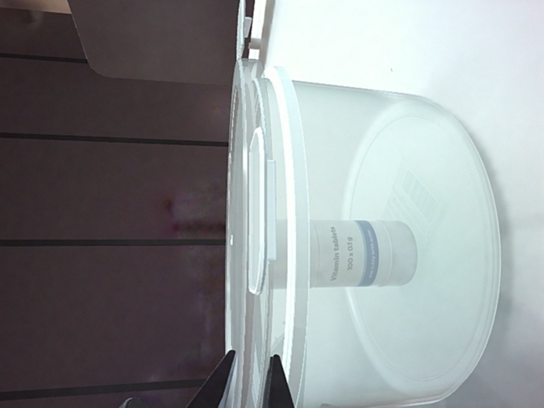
the surface at <165, 49> camera distance: 729 millimetres
measured depth of the surface at <533, 282>: 106 millimetres
the surface at <258, 40> z-depth: 731 millimetres
the surface at <83, 3> range from camera: 638 millimetres
farther from viewpoint the surface at <173, 61> vs the surface at <543, 177>: the surface at <173, 61>
